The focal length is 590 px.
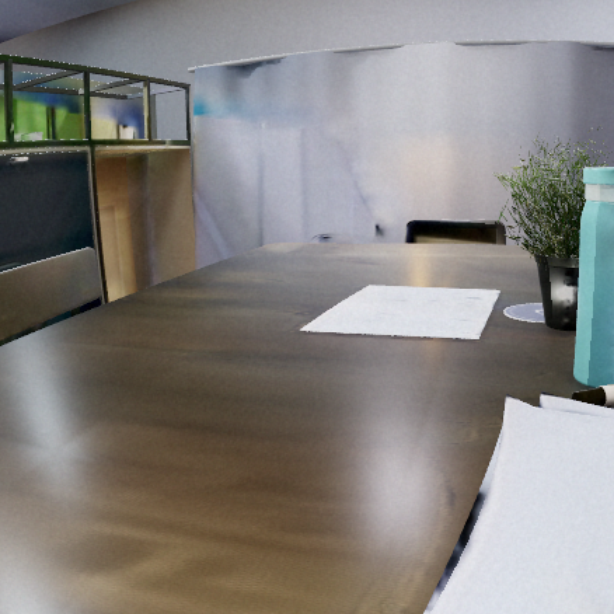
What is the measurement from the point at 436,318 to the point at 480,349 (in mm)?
133

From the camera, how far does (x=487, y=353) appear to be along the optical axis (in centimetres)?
60.6

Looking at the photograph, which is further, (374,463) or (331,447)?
(331,447)

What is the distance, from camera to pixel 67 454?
43.5cm

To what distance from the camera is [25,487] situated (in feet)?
1.262

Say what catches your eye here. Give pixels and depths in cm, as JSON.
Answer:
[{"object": "white paper sheet", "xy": [351, 313], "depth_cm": 80.8}, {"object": "teal bottle", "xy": [613, 292], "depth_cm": 45.2}, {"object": "potted green plant", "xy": [555, 285], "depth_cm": 65.1}]

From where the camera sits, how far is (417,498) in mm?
346

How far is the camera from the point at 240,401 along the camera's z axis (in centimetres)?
52.7

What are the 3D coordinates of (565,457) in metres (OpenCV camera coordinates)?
(0.164, 0.097, 0.346)

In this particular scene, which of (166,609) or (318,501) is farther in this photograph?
(318,501)

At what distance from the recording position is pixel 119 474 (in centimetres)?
40.2

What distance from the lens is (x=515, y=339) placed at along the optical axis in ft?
2.121

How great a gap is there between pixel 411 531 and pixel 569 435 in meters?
0.139

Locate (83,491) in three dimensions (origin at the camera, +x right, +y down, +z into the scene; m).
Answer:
(-0.157, 0.124, 0.379)

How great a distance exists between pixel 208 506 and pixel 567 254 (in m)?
0.524

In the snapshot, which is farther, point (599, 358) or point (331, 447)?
point (599, 358)

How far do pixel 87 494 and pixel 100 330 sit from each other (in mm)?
469

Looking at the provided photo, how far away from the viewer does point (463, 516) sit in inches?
12.60
